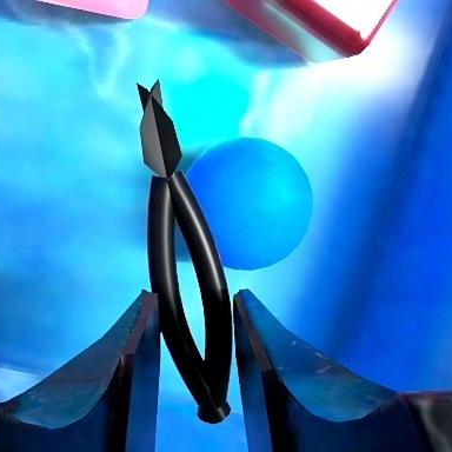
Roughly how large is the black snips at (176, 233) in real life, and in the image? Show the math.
True span ≈ 10.2 cm
Opposite edges: (140, 84), (221, 421)
Span in pixels = √((221 − 140)² + (421 − 84)²) = 347 px
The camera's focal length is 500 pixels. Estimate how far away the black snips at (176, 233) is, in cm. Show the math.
Depth = focal length × true span ÷ span in pixels = 500 × 10.2 ÷ 347 = 14.7 cm
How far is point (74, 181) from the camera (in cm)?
23.3
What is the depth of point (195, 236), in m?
0.14
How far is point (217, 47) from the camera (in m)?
0.22
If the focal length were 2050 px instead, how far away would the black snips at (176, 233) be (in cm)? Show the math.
Depth = focal length × true span ÷ span in pixels = 2050 × 10.2 ÷ 347 = 60.3 cm
